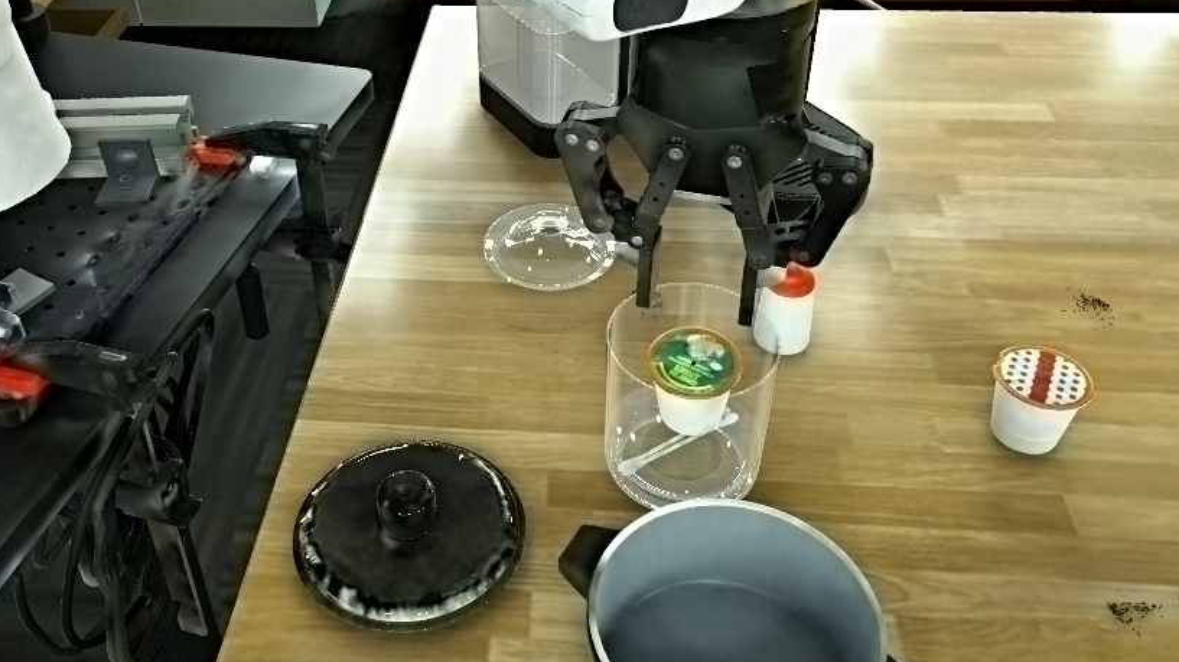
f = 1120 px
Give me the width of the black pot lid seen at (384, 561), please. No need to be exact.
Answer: 0.12 m
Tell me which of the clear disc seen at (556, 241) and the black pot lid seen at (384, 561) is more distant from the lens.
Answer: the clear disc
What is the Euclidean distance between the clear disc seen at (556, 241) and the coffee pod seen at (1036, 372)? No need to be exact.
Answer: 0.30 m
